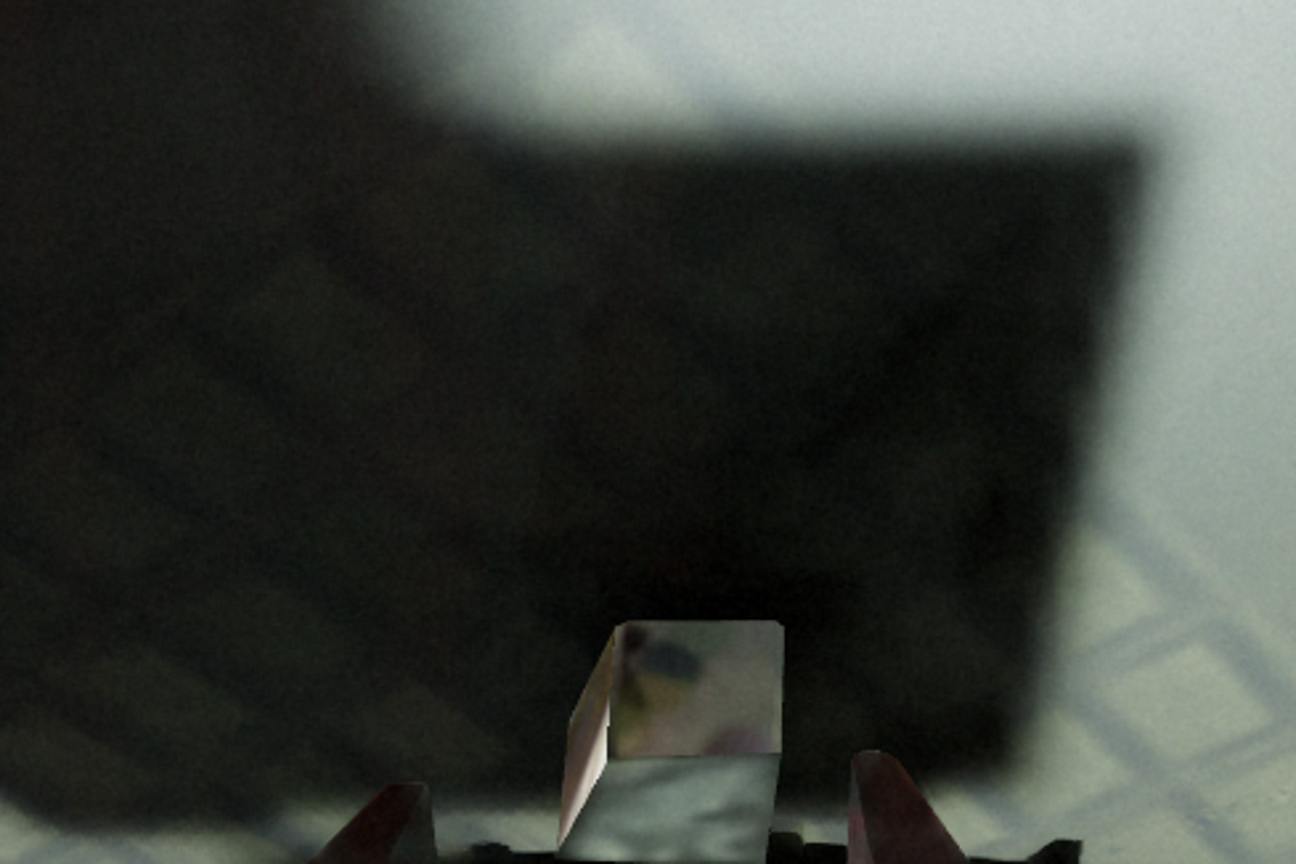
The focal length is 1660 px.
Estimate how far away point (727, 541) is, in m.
0.133
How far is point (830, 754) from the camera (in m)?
0.151
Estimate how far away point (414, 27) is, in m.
0.104
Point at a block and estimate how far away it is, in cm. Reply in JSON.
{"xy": [706, 783], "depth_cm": 13.1}
